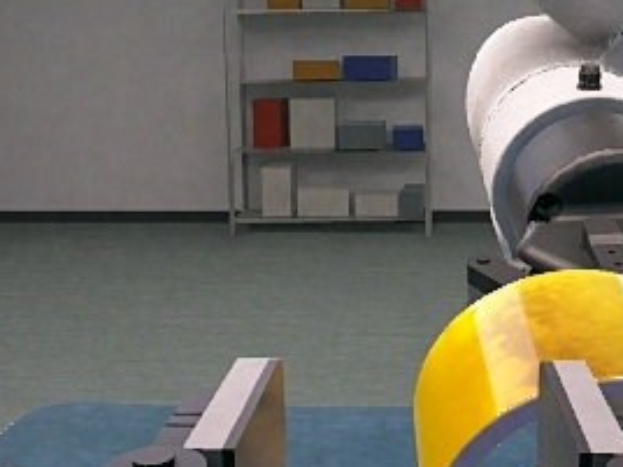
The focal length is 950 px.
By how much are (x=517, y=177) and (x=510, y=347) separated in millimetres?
173

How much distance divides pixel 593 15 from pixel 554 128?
0.083 meters

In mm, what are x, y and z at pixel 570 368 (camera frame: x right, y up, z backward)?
(40, -21, -144)

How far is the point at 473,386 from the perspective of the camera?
0.235m

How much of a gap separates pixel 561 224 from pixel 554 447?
236mm

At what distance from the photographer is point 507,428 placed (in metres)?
0.220

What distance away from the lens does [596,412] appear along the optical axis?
127mm

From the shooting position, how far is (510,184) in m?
0.407

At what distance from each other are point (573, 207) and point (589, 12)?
4.96 inches

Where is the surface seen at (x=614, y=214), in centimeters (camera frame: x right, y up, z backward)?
(11.8, 0.7, -36.3)

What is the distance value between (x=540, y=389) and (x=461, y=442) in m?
0.078

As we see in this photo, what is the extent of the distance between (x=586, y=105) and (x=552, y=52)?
80mm

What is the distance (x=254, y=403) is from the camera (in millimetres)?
135

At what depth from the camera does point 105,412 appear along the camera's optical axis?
42.35 inches

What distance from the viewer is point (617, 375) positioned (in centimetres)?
21.4

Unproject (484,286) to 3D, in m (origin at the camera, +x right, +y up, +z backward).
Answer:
(0.061, -0.019, -0.331)

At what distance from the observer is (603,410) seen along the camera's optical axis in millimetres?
128

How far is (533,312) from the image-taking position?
0.245 meters
